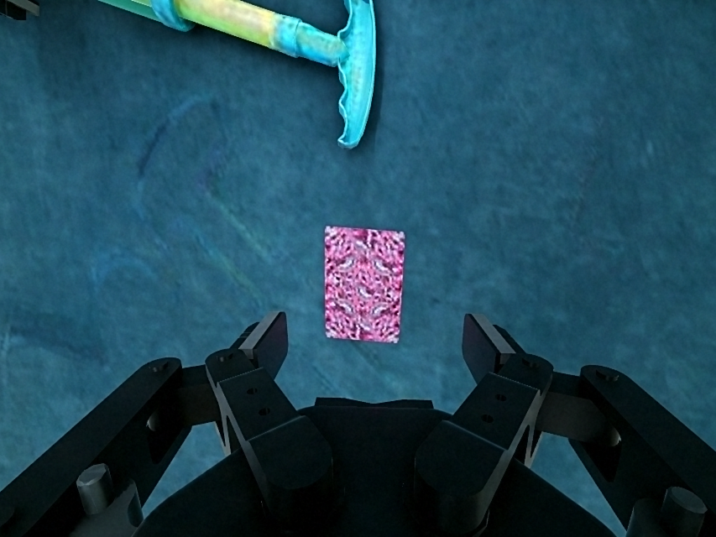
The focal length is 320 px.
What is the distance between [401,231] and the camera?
22.7 centimetres

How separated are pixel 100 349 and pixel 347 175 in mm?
247

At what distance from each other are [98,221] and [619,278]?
380 mm

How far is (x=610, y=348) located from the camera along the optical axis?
245mm

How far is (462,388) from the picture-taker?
0.259 meters

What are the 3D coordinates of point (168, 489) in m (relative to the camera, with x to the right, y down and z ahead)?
(-0.178, 0.208, 0.297)

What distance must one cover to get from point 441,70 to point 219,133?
0.149 meters

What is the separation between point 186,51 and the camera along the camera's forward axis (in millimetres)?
201

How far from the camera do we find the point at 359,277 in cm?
23.5

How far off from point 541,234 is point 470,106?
10.0cm

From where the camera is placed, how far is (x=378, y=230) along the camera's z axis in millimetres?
226

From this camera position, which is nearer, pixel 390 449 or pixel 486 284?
pixel 390 449

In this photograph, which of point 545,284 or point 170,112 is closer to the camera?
point 170,112

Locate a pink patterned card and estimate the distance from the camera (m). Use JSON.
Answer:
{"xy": [370, 316], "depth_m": 0.243}

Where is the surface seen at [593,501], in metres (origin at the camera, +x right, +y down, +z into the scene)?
(0.208, 0.206, 0.285)

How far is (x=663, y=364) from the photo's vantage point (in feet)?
0.812

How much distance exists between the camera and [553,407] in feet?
0.307

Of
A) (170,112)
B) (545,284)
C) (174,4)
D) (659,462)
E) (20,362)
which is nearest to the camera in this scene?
(659,462)
